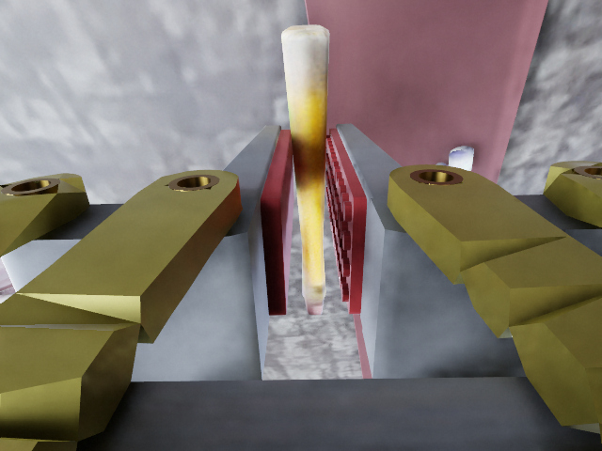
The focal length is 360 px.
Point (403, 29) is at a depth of one hundred eight millimetres.
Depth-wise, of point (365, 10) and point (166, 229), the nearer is point (166, 229).
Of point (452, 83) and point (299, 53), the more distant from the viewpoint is point (452, 83).
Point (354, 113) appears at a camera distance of one hundred twenty-seven millimetres.
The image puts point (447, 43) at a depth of one hundred eleven millimetres.
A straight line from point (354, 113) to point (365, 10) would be thirty-two millimetres long.
